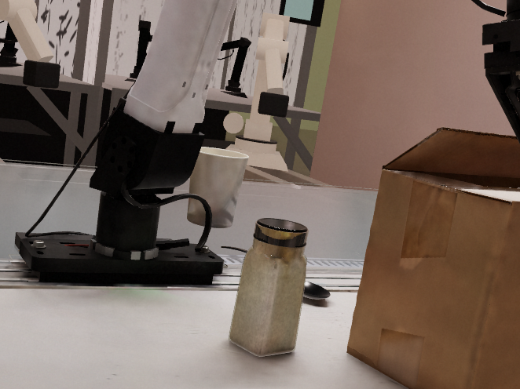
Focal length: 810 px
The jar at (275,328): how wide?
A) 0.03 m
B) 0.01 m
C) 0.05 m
C) 0.05 m
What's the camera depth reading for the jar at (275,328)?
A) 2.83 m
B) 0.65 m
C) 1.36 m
B) 0.65 m
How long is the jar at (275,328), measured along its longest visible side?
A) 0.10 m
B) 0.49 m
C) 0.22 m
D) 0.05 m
A) 0.10 m
